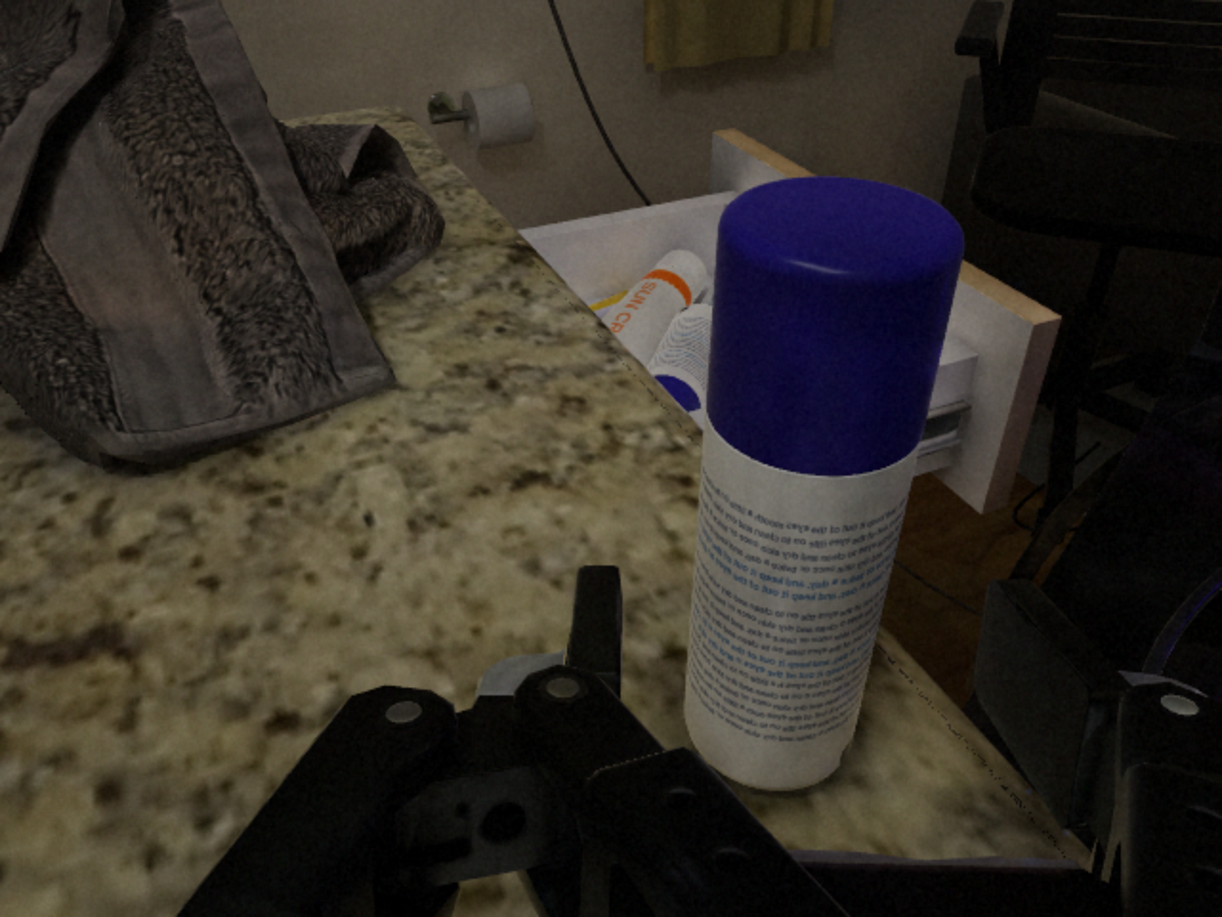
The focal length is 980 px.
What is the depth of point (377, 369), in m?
0.335
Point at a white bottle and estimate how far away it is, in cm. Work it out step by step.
Location: (789, 631)
Edge pixels: (693, 590), (878, 623)
Size in the image = √((878 - 693)² + (623 - 590)²) = 188 px
Real size ≈ 3.4 cm
Depth = focal length · real size / size in the image = 980 · 3.4 / 188 = 17.7 cm
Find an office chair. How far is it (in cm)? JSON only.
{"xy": [1137, 209], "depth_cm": 133.2}
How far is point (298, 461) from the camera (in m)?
0.302
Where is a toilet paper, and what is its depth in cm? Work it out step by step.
Location: (516, 119)
Edge pixels: (494, 86), (503, 146)
Size in the image = √((503 - 494)² + (146 - 86)²) = 61 px
Real size ≈ 10.0 cm
Depth = focal length · real size / size in the image = 980 · 10.0 / 61 = 160.7 cm
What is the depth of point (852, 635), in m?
0.177
